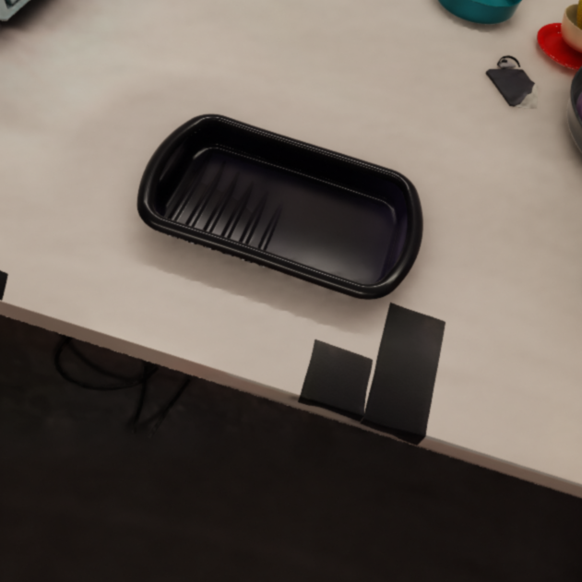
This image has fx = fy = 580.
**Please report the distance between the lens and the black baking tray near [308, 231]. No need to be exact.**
52 cm

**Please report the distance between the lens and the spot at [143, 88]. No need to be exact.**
60 cm

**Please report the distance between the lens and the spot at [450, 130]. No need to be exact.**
63 cm

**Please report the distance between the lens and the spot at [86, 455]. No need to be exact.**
113 cm

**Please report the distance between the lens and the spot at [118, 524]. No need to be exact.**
107 cm

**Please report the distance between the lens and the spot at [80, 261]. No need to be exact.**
48 cm

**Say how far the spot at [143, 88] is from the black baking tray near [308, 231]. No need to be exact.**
24 cm

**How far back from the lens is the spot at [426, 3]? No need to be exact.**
76 cm

